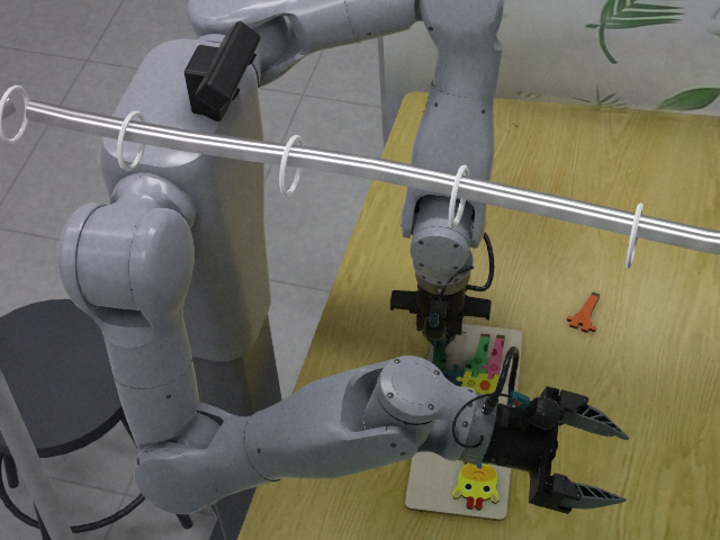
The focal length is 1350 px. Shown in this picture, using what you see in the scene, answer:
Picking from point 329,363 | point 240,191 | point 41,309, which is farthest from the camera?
point 41,309

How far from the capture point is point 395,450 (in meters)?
1.441

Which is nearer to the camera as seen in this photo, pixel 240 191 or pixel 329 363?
pixel 240 191

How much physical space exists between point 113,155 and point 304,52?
319 millimetres

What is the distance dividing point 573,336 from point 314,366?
1.264 feet

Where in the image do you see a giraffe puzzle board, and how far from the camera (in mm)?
[430,497], 1836 mm

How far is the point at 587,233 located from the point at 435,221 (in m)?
0.458

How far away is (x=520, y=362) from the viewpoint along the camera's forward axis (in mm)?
1979

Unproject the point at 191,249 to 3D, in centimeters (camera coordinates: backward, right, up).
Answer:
(-149.9, -18.6, 2.3)

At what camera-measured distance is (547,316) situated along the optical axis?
2.030 meters

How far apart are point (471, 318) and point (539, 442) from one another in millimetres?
593

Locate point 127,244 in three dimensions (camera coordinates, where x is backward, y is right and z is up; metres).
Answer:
(-1.428, -0.245, 0.027)

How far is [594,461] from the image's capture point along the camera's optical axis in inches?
73.45

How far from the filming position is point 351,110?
340.4 cm

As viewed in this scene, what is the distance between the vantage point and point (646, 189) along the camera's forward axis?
2.184m

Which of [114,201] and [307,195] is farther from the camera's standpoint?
[307,195]

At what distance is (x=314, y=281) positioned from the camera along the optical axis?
10.023ft

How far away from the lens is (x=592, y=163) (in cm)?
222.7
